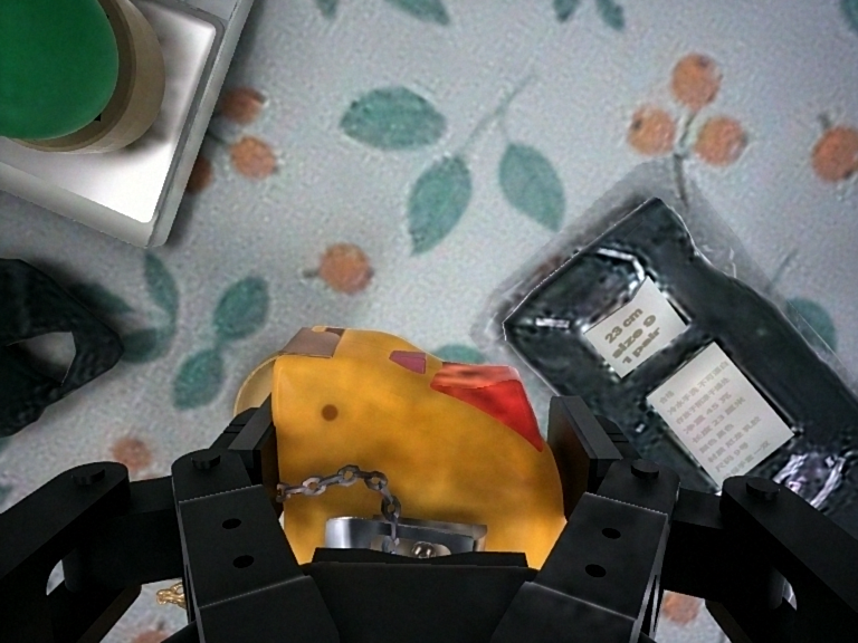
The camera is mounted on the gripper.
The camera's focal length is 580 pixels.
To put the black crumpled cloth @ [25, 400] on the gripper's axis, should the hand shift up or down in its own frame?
Go down.
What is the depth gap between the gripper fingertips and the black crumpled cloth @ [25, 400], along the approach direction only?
Approximately 4.1in.
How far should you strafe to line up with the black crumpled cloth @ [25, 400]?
7.2in left, roughly.
